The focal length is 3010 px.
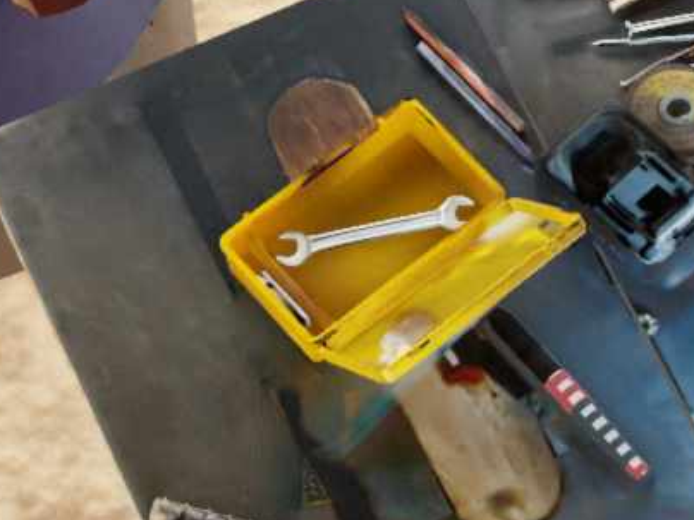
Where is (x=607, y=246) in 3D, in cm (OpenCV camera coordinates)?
(18.0, -1.0, 208.2)

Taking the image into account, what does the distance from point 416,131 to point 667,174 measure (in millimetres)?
182

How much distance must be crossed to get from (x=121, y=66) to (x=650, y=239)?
909 millimetres

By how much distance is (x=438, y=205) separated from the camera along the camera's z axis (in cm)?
210.8

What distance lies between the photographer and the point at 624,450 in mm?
2010

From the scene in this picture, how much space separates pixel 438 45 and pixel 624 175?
178 mm

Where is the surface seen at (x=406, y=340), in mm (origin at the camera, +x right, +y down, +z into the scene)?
(39, 53, 1974)

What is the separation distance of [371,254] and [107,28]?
2.758 feet

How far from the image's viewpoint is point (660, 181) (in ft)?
6.789

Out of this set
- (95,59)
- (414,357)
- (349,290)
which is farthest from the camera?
(95,59)

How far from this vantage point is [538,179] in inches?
82.48

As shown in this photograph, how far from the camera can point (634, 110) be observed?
2131 mm

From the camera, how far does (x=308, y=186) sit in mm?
2086

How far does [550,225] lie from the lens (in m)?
2.011

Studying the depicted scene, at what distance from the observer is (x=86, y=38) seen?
286.2cm

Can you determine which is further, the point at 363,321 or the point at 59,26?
the point at 59,26
